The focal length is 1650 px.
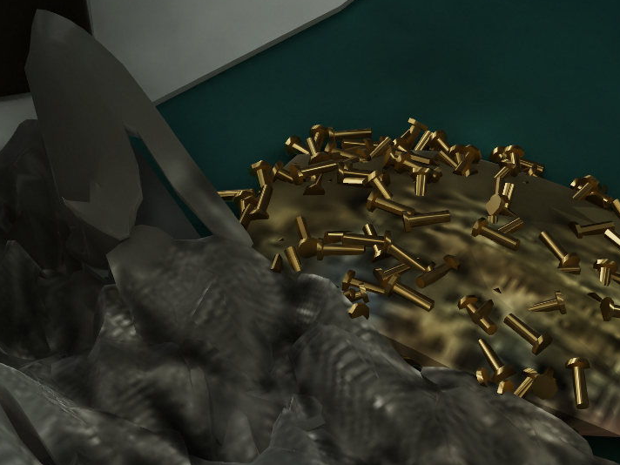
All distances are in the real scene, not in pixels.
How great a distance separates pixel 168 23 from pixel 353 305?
105mm

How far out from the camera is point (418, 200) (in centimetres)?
31.5

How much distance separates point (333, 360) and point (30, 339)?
0.199ft

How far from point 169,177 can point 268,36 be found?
6.8 centimetres

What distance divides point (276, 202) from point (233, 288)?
2.8 centimetres

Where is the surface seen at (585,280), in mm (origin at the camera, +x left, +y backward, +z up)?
(-51, -303, -9)

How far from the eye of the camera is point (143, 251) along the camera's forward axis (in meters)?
0.308

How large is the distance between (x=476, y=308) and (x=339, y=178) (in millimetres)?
43

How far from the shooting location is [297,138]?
34.1 centimetres

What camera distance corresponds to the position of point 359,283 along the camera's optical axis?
0.302 meters

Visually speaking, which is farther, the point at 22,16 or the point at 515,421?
the point at 22,16

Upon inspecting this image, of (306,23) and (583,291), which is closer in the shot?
(583,291)

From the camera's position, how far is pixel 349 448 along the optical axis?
28.1 cm

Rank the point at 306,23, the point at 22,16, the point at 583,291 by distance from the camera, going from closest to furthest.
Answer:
the point at 583,291
the point at 22,16
the point at 306,23

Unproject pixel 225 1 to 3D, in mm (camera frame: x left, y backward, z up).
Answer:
(19, -377, 53)

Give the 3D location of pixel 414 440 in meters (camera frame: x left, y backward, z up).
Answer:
(-0.018, -0.280, -0.035)

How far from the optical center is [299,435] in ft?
0.907

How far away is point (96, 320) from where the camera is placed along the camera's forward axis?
30.4 centimetres

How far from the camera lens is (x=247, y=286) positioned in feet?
0.991

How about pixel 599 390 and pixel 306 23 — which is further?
pixel 306 23

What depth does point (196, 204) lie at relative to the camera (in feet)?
1.019

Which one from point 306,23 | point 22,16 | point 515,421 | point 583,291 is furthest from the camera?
point 306,23
